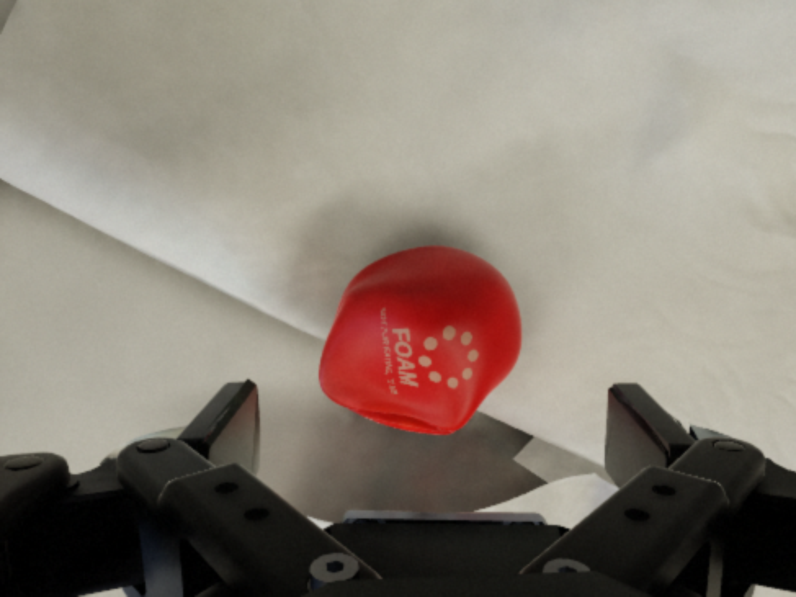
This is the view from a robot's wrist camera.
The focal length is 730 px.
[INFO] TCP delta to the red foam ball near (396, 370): left 10 mm, up 2 mm, forward 26 mm
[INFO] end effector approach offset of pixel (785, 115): 64 mm
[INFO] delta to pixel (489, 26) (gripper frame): right 19 mm, up 100 mm, forward 67 mm
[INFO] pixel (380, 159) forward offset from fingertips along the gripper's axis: 65 mm
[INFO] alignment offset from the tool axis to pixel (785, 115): right 113 mm, up 74 mm
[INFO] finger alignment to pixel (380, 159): left 16 mm, up 60 mm
